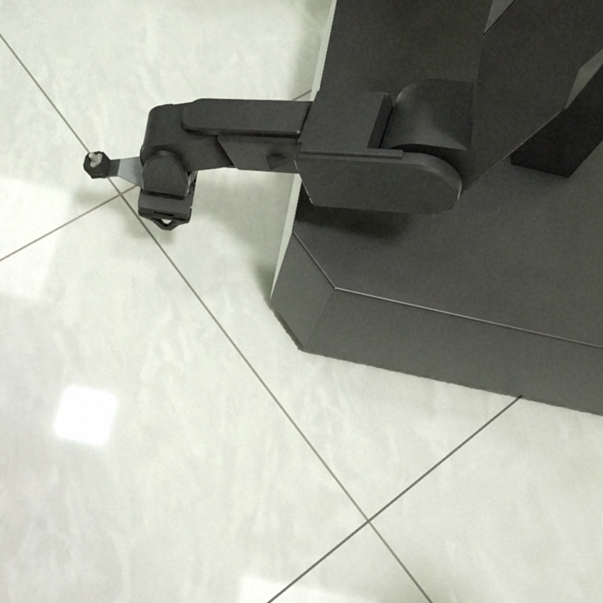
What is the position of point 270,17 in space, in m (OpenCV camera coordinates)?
(-0.054, -0.492, 1.347)

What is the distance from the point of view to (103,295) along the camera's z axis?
109.9 cm

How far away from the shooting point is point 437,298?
915 millimetres

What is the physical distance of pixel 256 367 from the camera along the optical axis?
1.094 m

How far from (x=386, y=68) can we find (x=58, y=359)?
0.594m

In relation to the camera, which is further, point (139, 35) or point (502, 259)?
point (139, 35)

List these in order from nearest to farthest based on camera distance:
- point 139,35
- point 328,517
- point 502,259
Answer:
point 502,259 < point 328,517 < point 139,35

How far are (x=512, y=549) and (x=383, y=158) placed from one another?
60.1 centimetres

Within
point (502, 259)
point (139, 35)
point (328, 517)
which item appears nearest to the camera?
point (502, 259)

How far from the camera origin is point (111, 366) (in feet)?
3.479

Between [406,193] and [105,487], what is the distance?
0.548m

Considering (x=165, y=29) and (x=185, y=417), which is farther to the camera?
(x=165, y=29)

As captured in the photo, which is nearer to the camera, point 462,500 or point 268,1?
point 462,500

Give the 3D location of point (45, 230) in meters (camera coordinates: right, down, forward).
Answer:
(-0.374, -0.104, 1.124)

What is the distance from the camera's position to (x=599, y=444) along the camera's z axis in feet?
3.720

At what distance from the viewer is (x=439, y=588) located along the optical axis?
39.97 inches

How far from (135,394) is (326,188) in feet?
1.394

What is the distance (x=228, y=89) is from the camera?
127.4cm

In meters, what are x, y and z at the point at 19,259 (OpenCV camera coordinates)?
(-0.403, -0.060, 1.099)

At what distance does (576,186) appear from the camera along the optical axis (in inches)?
39.87

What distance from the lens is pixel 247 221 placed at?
1.183 m

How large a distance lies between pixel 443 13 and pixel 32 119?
2.082ft

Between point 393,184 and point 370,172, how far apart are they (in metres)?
0.026
